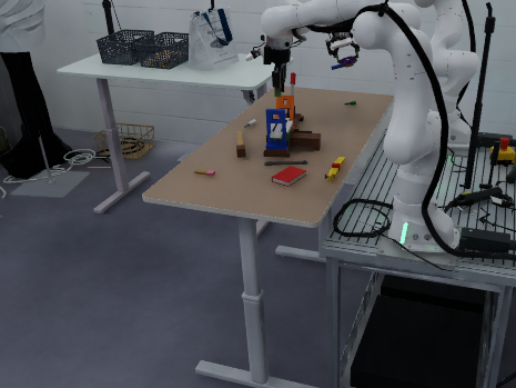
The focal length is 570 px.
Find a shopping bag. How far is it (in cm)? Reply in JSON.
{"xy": [206, 49], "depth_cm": 298.8}
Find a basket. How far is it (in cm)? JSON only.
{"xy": [147, 47], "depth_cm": 318.0}
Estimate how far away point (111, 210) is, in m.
3.591
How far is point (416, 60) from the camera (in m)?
1.530
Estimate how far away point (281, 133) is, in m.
2.063
